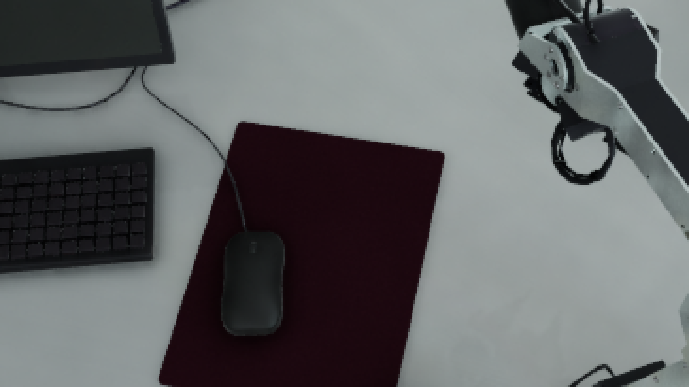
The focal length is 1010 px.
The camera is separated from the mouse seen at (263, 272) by 4 ft.
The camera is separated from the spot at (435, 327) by 4 ft.
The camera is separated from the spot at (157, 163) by 4 ft.
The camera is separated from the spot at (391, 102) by 4 ft.
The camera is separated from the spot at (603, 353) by 4 ft.
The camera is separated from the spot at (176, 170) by 4 ft.
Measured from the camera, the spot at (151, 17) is 4 ft away.
